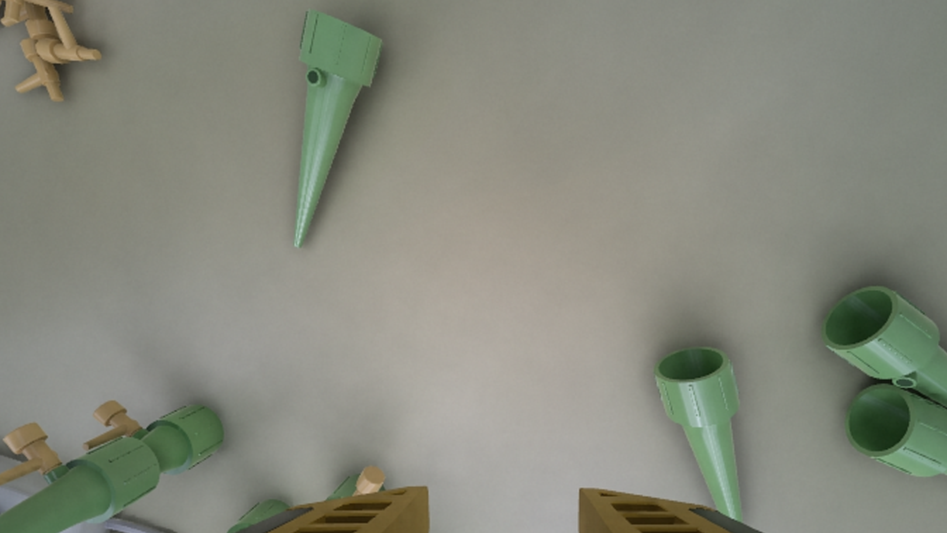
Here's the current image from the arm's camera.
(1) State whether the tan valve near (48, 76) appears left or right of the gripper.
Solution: left
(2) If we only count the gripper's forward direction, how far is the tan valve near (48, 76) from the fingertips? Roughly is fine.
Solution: 12 cm
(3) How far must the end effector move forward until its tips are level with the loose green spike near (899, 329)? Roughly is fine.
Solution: 4 cm
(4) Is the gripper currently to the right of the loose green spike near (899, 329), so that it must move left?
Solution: nope
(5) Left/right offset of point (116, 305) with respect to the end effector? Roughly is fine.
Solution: left: 22 cm
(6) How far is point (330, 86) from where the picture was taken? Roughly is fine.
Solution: 19 cm
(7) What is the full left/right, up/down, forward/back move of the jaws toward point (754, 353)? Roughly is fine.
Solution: right: 11 cm, up: 3 cm and forward: 8 cm
